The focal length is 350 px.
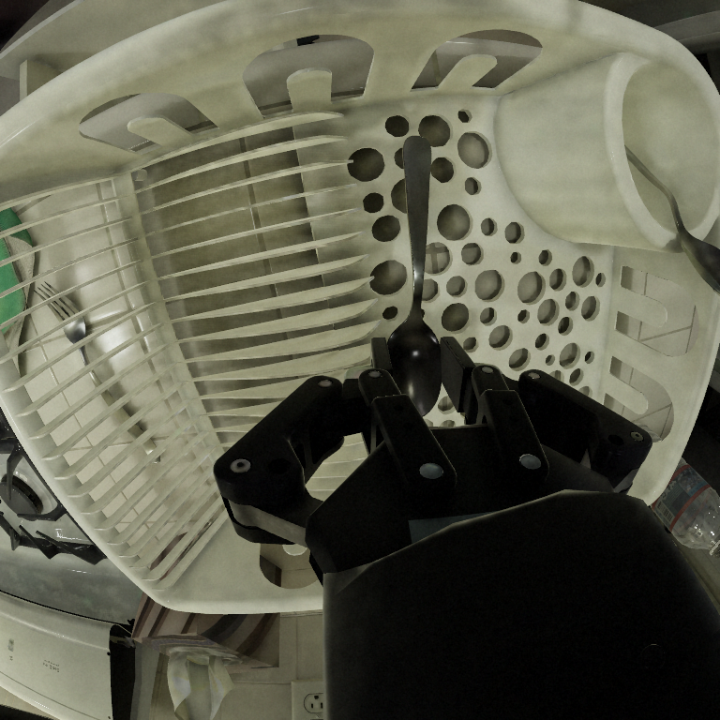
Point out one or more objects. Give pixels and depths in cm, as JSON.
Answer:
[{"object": "tissue", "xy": [197, 680], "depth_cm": 21.5}, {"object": "white dish rack", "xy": [570, 125], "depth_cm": 12.3}, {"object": "utensil", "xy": [700, 260], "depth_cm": 11.7}, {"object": "spoon", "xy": [409, 348], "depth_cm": 17.3}]

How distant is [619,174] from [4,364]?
313 mm

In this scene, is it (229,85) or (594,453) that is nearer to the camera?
(594,453)

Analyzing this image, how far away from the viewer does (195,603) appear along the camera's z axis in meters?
0.204

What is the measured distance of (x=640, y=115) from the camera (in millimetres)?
139

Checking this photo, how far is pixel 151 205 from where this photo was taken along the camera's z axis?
0.191 m

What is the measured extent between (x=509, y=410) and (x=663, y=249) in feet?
0.460

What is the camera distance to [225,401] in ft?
0.850

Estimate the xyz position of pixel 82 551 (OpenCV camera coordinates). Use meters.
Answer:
(-0.390, 0.270, 0.334)

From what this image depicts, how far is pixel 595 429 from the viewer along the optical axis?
0.094 meters

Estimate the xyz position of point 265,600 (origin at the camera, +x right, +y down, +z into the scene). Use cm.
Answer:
(-6.8, 17.3, 20.6)

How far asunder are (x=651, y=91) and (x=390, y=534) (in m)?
0.264

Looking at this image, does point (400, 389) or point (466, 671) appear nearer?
point (466, 671)

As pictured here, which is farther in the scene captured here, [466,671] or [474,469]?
[474,469]

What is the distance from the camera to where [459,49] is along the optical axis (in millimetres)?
164

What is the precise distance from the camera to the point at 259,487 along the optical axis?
7.9cm

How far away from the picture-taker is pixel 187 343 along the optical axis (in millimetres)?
236

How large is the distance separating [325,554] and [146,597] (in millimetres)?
357
